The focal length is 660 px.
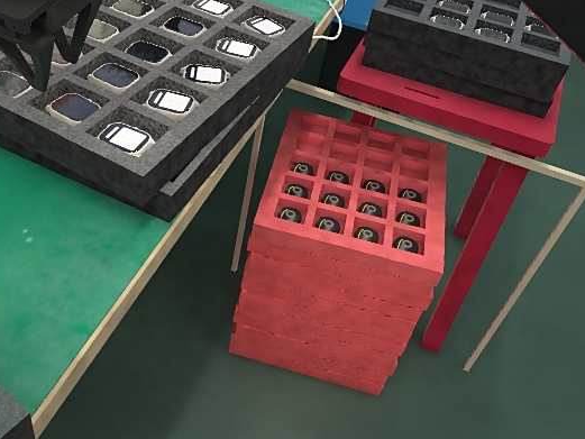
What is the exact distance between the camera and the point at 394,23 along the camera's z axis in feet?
3.672

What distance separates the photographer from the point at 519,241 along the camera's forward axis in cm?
185.3

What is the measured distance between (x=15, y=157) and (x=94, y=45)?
0.498 ft

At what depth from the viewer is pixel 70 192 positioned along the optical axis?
0.636 metres

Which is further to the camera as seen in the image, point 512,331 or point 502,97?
point 512,331

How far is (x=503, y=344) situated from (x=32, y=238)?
1.264 m

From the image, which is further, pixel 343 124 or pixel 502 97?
pixel 343 124

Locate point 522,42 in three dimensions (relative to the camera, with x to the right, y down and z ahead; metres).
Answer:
(0.375, -0.294, 1.149)

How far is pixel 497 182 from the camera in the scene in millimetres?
1223

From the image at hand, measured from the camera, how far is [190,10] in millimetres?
785

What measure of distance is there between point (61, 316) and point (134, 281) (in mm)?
72

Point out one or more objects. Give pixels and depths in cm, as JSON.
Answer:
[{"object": "red parts crate", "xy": [372, 154], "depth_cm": 136.3}]

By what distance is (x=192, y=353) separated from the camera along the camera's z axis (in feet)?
4.611

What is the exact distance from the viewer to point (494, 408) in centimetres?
146.0

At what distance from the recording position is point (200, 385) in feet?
4.442

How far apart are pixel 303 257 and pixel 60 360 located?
2.339 feet

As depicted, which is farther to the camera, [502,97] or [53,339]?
[502,97]

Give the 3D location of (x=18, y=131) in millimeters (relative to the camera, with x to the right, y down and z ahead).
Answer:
(-266, -85, 608)
